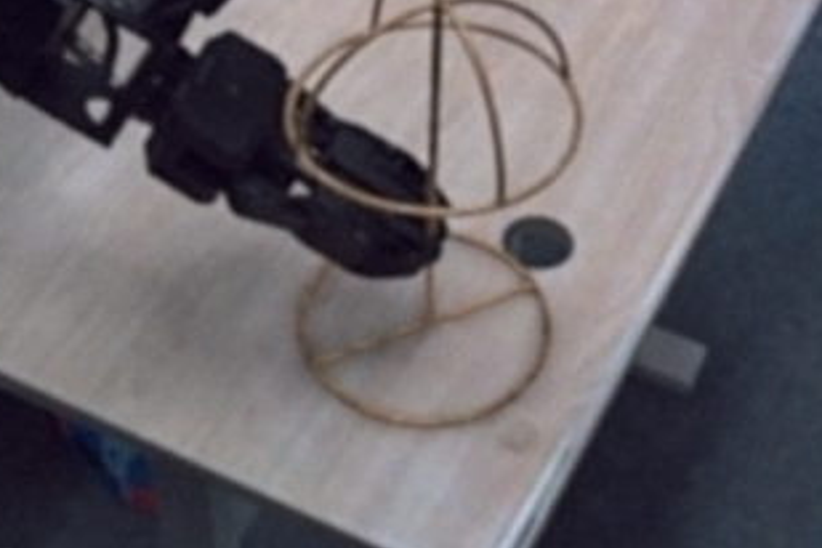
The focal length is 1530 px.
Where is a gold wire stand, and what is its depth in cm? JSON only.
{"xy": [347, 54], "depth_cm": 76.2}
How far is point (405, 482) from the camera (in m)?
0.873
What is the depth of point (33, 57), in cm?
81.0
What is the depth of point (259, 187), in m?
0.843
